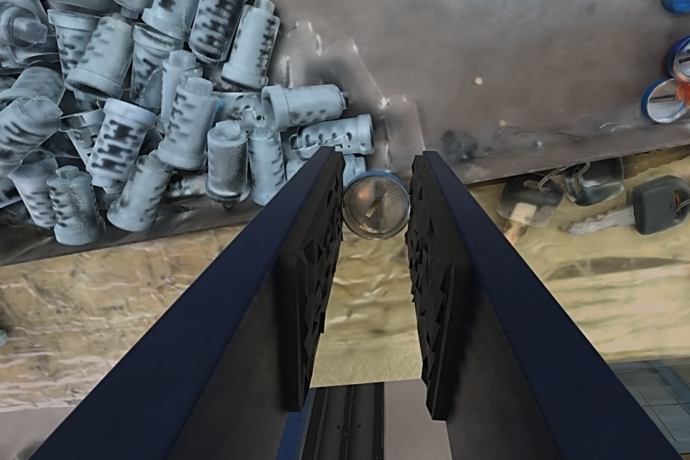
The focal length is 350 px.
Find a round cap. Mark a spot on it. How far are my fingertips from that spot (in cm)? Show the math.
Where the fingertips would meet: at (376, 199), depth ≈ 9.1 cm
Round cap: at (361, 194), depth ≈ 8.9 cm
Forward = object depth - fingertip depth = 8.9 - 9.1 = -0.2 cm
Right of the fingertips ≈ -0.4 cm
Down from the fingertips ≈ -0.1 cm
Straight-line distance = √(forward² + right² + down²) = √((-0.2)² + (-0.4)² + (-0.1)²) = 0.5 cm
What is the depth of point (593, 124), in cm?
14.9
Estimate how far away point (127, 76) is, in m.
0.150
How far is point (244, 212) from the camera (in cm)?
15.3
